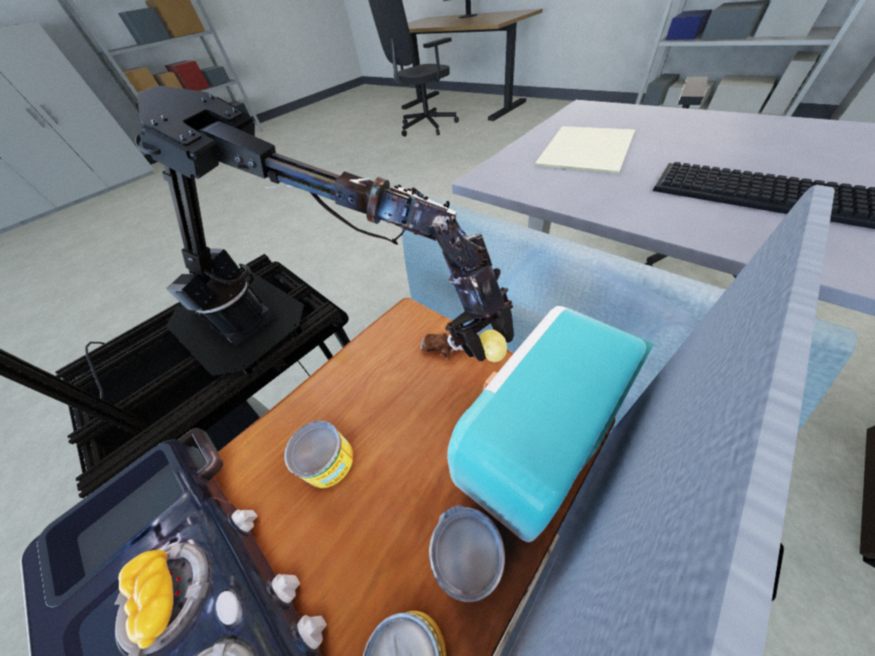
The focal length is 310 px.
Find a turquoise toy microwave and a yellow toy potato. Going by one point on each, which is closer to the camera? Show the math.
Turquoise toy microwave: pixel (519, 452), depth ≈ 25.0 cm
Yellow toy potato: pixel (494, 352), depth ≈ 38.8 cm
Depths: 25.0 < 38.8
Answer: turquoise toy microwave
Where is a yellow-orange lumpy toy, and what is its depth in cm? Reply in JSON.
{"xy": [155, 588], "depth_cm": 28.9}
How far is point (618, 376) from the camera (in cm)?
28.5
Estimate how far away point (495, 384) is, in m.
0.292
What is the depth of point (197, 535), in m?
0.341
